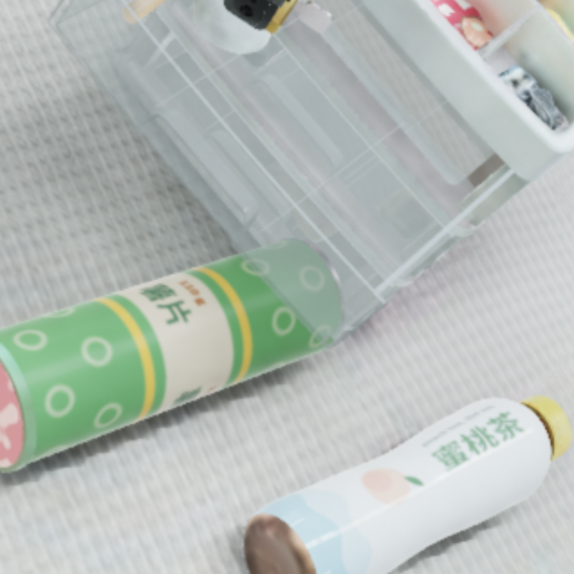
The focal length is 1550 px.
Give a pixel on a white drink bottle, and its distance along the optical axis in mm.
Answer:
(322, 558), 771 mm

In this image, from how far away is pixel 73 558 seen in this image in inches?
30.32

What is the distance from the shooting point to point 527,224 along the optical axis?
3.419 feet

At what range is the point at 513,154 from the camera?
773 millimetres

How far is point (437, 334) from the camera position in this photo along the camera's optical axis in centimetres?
95.6

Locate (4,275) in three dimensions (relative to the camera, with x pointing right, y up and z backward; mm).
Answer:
(-148, 6, -822)

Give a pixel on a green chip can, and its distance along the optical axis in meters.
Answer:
(83, 354), 0.747 meters

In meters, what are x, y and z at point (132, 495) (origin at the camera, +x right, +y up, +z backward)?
(-0.079, -0.107, -0.802)

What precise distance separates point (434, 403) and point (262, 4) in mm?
343

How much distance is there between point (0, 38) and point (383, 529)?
0.354 m

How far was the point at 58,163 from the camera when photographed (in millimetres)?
872

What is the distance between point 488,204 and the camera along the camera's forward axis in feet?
2.659

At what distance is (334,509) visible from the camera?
788mm

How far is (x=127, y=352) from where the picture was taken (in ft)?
2.494
